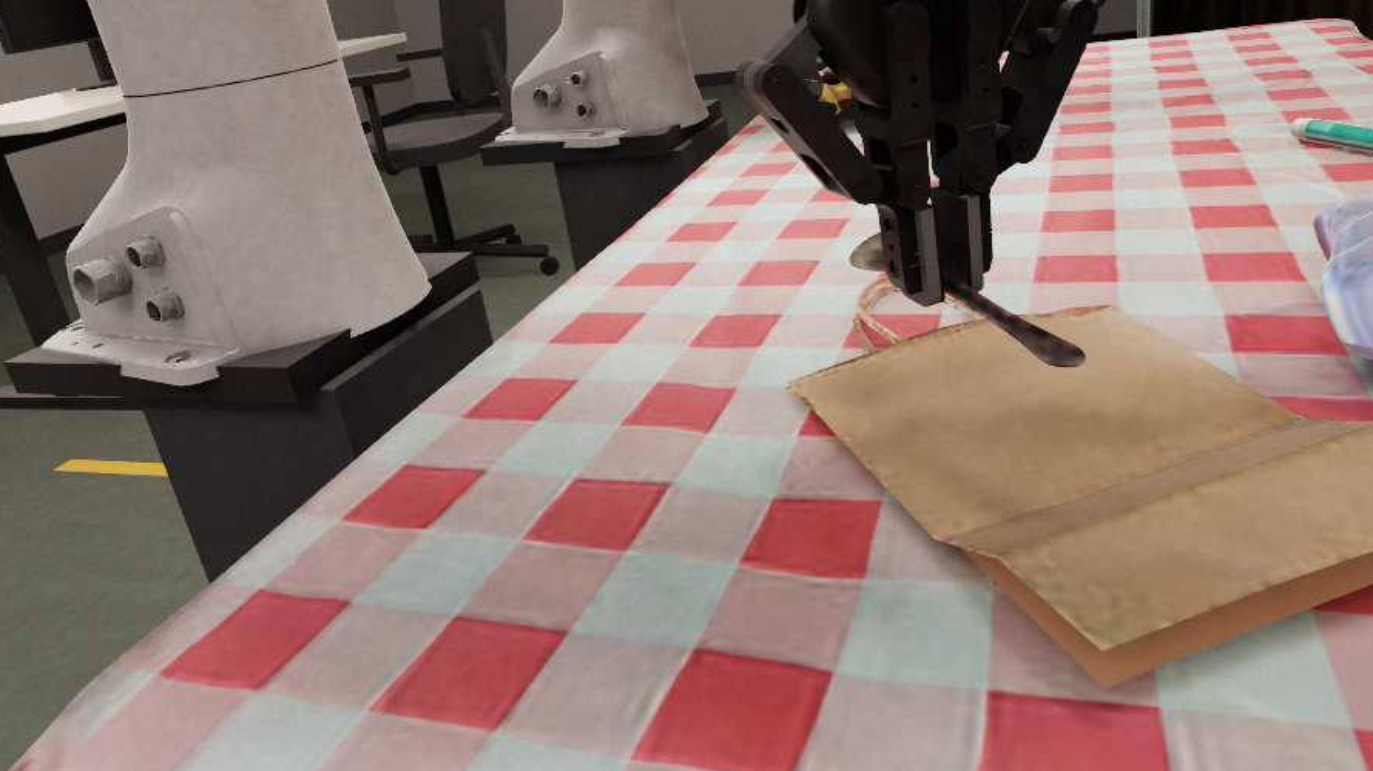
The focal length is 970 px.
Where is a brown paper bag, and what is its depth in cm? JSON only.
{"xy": [1157, 542], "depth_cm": 26.9}
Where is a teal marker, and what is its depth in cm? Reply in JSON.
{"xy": [1367, 138], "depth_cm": 61.8}
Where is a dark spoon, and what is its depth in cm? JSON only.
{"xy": [1039, 344], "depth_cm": 30.6}
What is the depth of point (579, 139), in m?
0.95
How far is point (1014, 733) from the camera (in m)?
0.23
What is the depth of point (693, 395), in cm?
43.0
